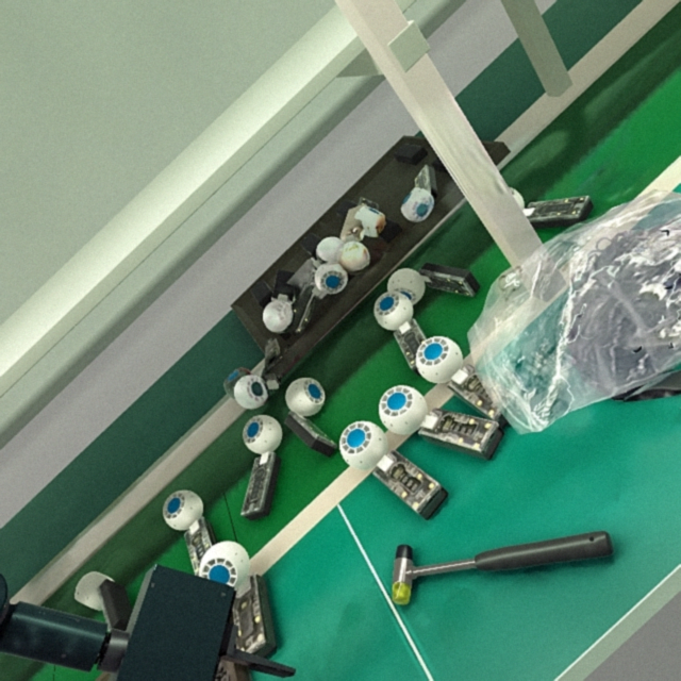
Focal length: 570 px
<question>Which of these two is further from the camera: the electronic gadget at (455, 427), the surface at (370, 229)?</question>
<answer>the surface at (370, 229)</answer>
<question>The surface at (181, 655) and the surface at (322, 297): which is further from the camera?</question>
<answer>the surface at (322, 297)</answer>
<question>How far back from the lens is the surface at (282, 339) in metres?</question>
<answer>approximately 1.196 m</answer>
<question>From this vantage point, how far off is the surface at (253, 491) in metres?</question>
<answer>approximately 0.902 m</answer>
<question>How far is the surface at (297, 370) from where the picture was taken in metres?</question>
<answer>approximately 1.108 m</answer>
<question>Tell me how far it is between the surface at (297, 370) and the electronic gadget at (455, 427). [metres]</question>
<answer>approximately 0.460 m</answer>
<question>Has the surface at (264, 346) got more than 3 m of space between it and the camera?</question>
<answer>nope</answer>
